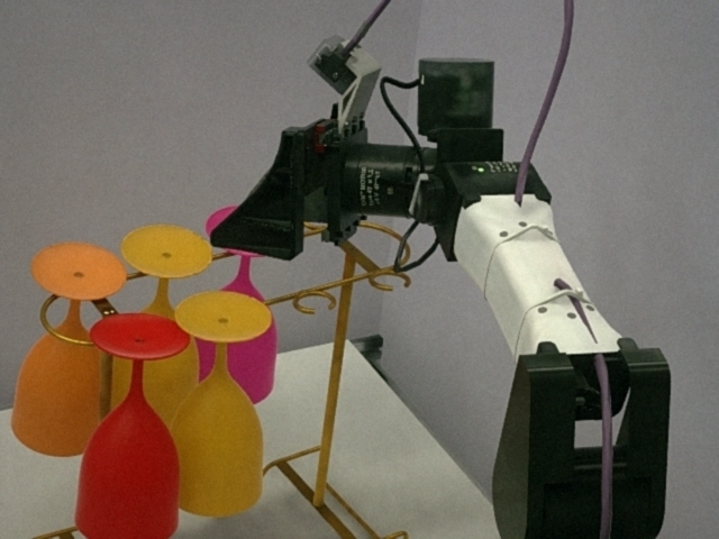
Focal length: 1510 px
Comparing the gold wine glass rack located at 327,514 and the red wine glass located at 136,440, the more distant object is the gold wine glass rack.
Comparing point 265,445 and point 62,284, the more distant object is point 265,445.
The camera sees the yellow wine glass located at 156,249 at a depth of 124 cm.
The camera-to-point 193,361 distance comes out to 129 cm.
